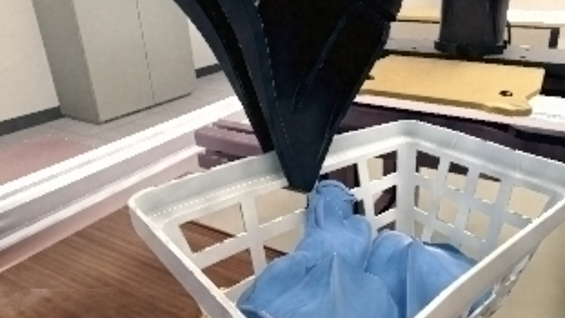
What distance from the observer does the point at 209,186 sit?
0.164 m

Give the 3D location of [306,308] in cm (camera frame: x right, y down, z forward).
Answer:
(1.0, 4.2, 12.4)

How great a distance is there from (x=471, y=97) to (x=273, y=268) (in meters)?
0.180

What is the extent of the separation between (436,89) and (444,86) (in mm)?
12

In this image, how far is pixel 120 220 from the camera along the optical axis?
350 millimetres

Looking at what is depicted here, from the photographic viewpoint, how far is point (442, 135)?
203 millimetres

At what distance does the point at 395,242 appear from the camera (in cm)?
17.9

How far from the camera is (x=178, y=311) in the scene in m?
0.255

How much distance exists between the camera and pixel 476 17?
0.325 m

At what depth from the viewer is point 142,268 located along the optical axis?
295 mm

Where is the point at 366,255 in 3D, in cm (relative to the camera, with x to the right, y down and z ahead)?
(4.0, 4.0, 17.8)

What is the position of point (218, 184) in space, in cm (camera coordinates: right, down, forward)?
(-2.0, 0.8, 16.6)

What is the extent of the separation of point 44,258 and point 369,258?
0.773ft

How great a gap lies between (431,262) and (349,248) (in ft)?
0.114

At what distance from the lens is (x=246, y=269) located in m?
0.280

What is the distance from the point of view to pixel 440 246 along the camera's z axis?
0.630 ft
